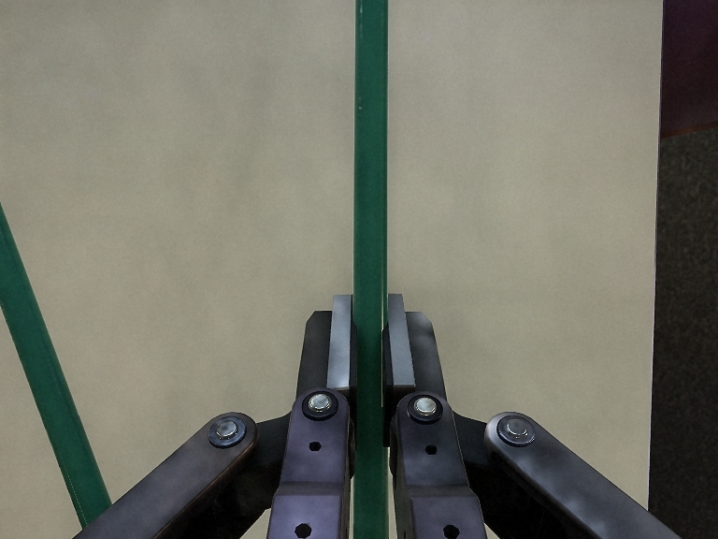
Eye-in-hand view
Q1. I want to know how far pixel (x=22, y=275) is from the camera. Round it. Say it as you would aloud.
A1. fifteen centimetres

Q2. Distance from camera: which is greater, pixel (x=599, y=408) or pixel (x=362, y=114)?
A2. pixel (x=599, y=408)

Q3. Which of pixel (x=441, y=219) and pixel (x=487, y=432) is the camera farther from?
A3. pixel (x=441, y=219)

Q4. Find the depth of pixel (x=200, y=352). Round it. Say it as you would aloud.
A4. twenty-four centimetres

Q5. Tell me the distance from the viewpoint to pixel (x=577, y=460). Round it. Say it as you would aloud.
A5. eleven centimetres

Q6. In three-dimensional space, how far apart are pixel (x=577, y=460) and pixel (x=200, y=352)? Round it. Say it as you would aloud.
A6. sixteen centimetres

